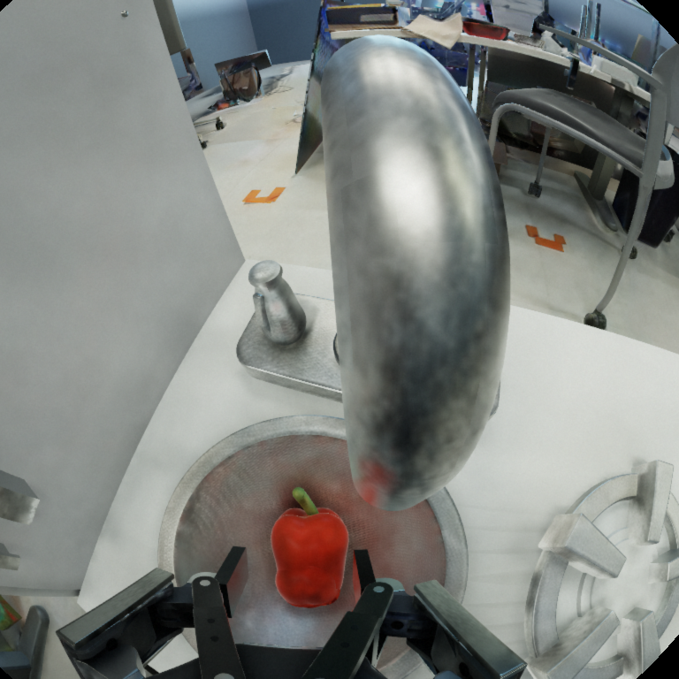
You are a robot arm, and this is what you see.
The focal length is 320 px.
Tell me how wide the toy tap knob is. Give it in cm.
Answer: 2.3
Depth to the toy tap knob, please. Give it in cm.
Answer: 15.7
